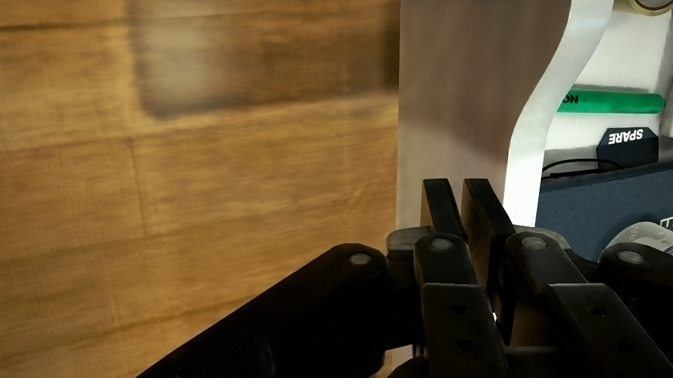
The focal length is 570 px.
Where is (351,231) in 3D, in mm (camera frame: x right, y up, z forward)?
(24, -67, 887)

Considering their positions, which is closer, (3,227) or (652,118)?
(652,118)

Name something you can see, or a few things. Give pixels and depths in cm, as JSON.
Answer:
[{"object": "green craft knife", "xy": [613, 101], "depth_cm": 29.0}]

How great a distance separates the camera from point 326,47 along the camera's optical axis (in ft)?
2.495

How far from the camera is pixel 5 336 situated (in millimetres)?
738

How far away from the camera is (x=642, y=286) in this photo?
11.2 cm

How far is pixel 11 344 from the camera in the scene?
2.444 feet

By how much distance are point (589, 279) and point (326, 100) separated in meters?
0.687

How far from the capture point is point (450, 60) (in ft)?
0.723

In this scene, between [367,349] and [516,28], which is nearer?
[367,349]

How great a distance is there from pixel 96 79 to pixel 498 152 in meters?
0.587

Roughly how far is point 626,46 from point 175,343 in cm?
73.3

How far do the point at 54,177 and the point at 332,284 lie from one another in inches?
26.48

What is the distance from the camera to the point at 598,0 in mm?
163

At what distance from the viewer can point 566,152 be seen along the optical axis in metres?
0.308

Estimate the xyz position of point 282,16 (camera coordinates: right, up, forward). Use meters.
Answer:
(-0.068, 0.220, 0.723)

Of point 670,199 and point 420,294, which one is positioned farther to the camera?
point 670,199

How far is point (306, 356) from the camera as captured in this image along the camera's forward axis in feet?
0.346
